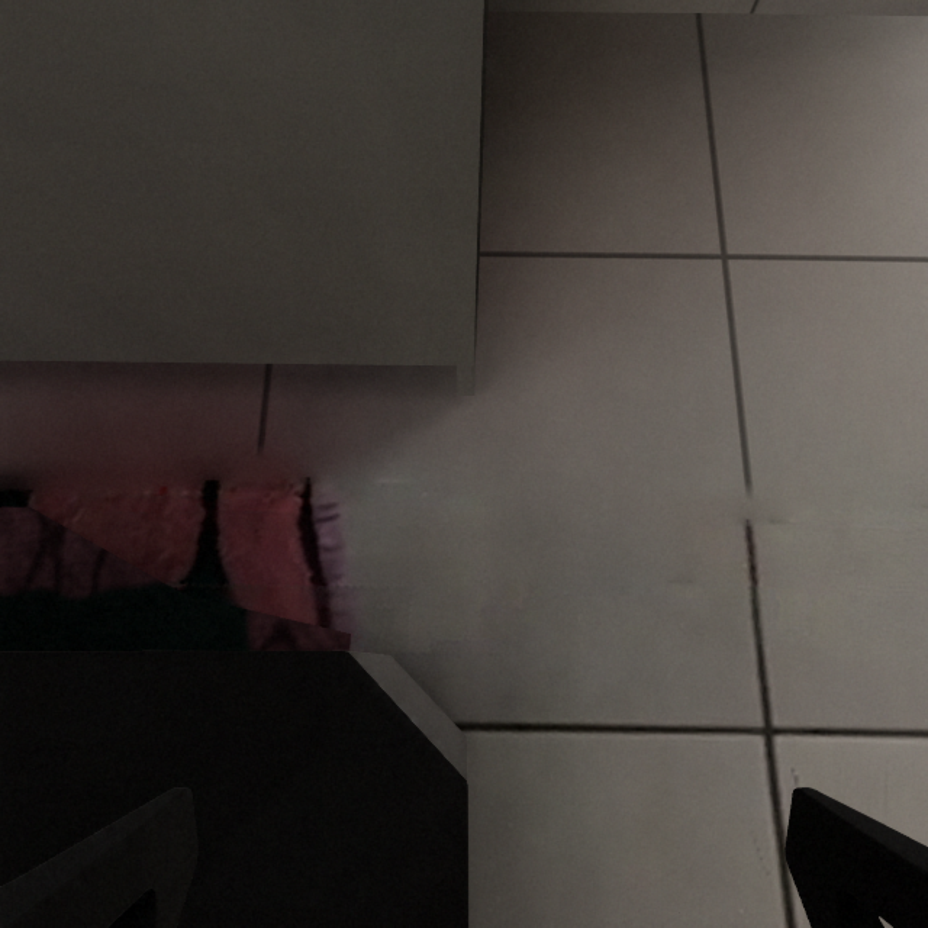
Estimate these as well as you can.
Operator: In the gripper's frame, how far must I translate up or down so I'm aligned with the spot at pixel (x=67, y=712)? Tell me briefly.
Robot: The gripper should go 0.11 m down.
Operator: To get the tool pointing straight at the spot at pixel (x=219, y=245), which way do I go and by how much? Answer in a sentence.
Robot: For the TCP to aim directly at the spot at pixel (x=219, y=245), the required in-plane correction is 0.14 m to the left and 0.12 m up.
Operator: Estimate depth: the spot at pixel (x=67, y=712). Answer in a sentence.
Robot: In this image, the depth of the spot at pixel (x=67, y=712) is roughly 0.33 m.
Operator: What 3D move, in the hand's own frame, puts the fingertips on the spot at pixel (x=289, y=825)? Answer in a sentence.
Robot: The TCP reaches the spot at pixel (x=289, y=825) after a tool-frame translation of 0.09 m to the left, 0.16 m down and 0.17 m forward.
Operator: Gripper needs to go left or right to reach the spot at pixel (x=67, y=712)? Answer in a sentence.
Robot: With the gripper as reference, the spot at pixel (x=67, y=712) sits to the left.
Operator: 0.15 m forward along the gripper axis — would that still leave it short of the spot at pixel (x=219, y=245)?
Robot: yes
